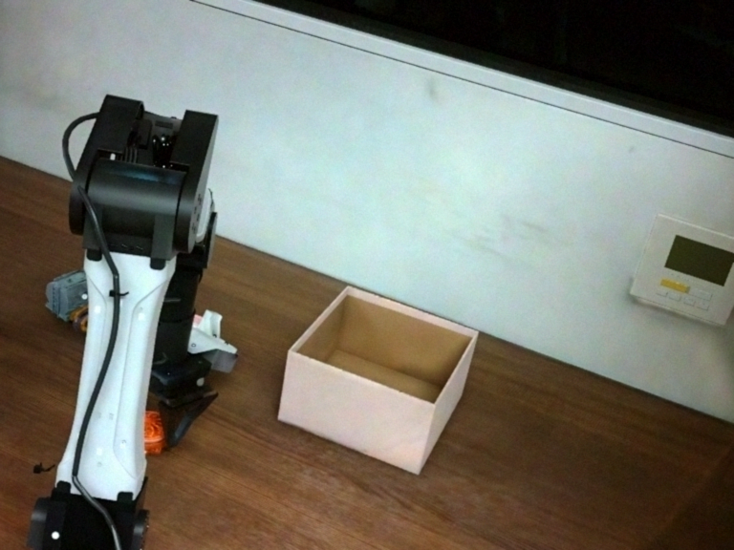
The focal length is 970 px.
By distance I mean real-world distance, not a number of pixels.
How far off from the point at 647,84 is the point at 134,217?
2.601 ft

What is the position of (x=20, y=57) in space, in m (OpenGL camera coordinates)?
(-0.563, 0.353, -1.582)

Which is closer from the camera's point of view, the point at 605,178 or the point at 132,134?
the point at 132,134

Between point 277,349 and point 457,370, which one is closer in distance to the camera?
point 457,370

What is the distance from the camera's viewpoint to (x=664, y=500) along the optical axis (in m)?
1.176

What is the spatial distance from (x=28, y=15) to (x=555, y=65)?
32.89 inches

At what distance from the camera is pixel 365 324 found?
130.0 centimetres

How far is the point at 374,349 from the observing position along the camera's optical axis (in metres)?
1.311

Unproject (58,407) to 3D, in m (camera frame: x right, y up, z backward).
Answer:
(-0.360, -0.155, -1.137)

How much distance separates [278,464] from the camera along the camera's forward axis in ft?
3.659

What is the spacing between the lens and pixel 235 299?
55.42 inches

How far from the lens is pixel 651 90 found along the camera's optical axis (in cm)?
126.8

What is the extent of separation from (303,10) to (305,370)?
0.540 metres

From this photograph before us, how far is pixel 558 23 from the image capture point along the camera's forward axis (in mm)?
1280

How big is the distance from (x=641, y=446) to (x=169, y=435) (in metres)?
0.609

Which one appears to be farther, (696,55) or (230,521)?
(696,55)

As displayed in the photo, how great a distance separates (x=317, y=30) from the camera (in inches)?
53.59
